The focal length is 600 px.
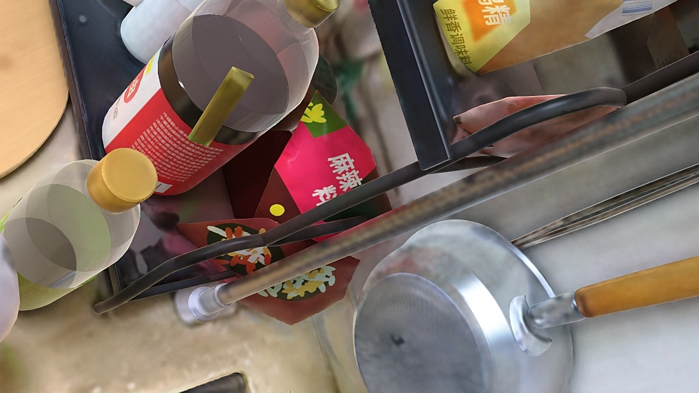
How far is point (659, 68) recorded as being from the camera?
1.312 ft

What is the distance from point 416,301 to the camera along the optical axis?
49.2cm

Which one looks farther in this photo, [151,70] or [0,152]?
[0,152]

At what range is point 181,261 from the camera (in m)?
0.441

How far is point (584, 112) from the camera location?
1.080 ft

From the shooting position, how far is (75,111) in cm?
55.5

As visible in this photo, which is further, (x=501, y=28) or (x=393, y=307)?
(x=393, y=307)

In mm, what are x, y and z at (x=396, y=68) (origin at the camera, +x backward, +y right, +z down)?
(-351, 27, -75)

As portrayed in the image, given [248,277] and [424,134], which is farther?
[248,277]

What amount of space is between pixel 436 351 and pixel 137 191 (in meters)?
0.268

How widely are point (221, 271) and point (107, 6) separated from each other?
0.296 m

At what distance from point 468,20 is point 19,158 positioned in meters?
0.398

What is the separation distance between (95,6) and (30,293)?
30.9 centimetres

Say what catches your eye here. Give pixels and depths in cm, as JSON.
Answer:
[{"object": "metal pole", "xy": [541, 156], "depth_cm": 33.8}, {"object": "aluminium saucepan", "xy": [475, 325], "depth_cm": 45.5}, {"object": "thin metal rod", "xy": [531, 236], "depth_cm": 49.3}]

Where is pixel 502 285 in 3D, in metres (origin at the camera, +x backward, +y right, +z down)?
(-0.472, 0.121, 0.071)

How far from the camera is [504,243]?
19.95 inches

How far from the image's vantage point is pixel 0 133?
1.693 feet

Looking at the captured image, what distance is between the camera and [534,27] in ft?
1.183
